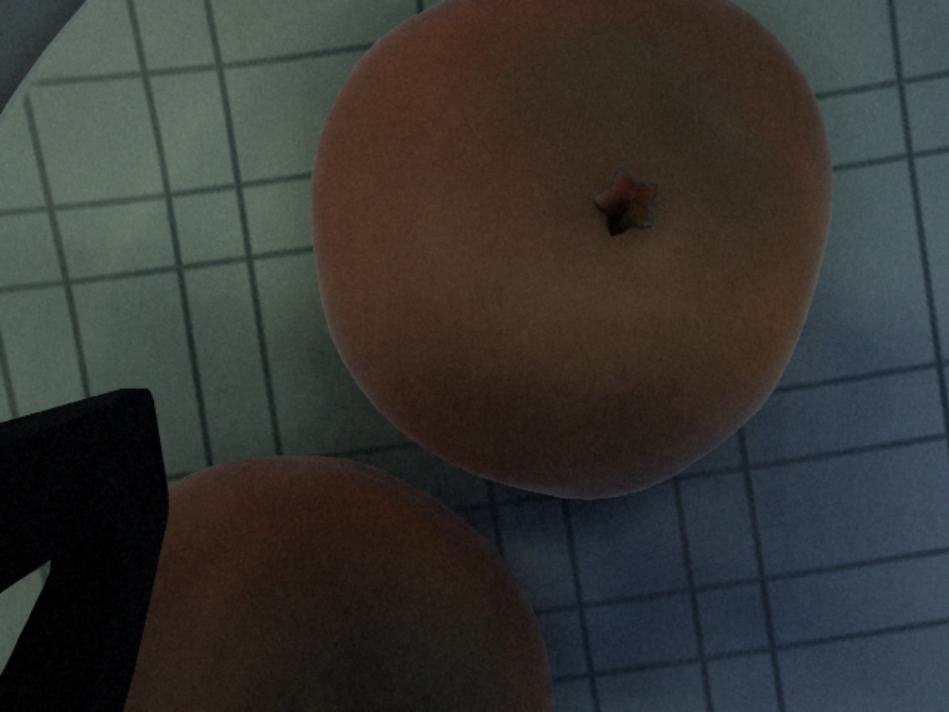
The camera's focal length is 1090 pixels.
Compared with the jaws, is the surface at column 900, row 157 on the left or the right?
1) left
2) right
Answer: 2
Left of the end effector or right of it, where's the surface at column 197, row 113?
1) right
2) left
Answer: 2
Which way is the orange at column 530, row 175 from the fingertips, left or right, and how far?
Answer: left by 6 mm
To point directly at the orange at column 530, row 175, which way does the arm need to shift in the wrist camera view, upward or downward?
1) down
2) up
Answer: 2
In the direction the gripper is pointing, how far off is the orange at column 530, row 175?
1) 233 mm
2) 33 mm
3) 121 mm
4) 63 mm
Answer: 2
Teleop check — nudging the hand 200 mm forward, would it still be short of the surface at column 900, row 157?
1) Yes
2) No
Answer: 2
